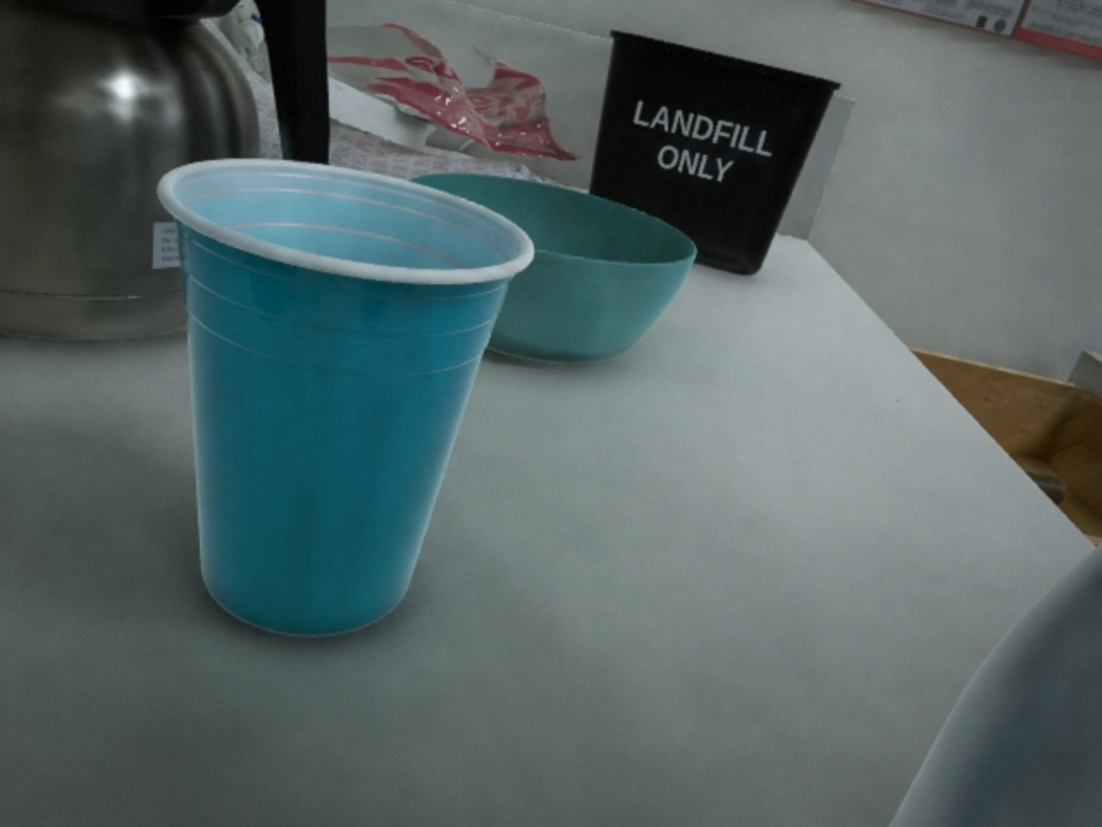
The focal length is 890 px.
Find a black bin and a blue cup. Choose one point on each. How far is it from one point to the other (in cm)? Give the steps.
Black bin: at (703, 130), depth ≈ 71.7 cm
Blue cup: at (381, 359), depth ≈ 20.7 cm
Gap across the image ≈ 27.0 cm
Depth gap = 71.7 - 20.7 = 51.0 cm
Total distance = √(gap across the image² + depth gap²) = √(27.0² + 51.0²) = 57.7 cm
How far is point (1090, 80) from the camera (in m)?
0.92
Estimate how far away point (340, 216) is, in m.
0.27
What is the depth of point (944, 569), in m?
0.37
